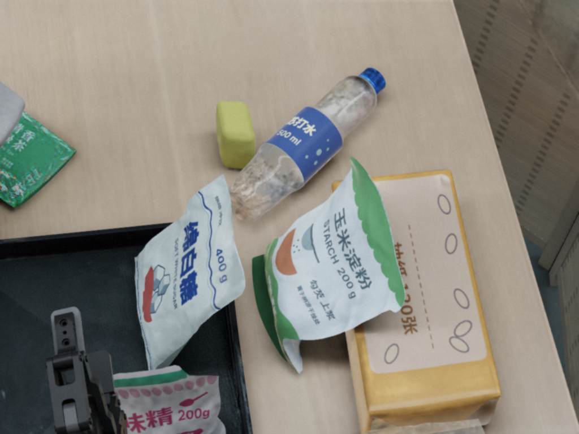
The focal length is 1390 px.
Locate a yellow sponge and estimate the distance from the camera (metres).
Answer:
[228, 128], 1.457 metres

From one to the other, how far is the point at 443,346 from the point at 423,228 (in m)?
0.129

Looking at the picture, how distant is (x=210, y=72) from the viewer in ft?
5.163

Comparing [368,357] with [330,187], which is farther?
[330,187]

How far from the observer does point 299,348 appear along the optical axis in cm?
141.8

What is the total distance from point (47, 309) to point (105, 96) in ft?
0.874

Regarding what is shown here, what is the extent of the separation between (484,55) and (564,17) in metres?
0.192

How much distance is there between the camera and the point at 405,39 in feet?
5.270

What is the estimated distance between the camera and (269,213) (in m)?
1.491

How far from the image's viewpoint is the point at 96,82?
1.561m

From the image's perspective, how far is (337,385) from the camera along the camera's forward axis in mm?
1400

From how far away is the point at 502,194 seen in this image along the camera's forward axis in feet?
4.966

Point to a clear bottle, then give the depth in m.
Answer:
(337, 116), 1.491 m

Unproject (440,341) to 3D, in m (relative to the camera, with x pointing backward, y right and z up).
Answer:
(-1.343, 0.145, -0.120)

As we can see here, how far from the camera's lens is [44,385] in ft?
4.539

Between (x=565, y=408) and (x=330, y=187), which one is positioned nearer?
(x=565, y=408)

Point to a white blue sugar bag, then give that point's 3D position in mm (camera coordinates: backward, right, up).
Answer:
(182, 265), at (-1327, -102, -47)

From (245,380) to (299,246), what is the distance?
14.7 cm

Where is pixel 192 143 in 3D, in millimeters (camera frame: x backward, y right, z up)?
(-1528, -106, 81)

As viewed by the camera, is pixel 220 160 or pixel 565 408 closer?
pixel 565 408
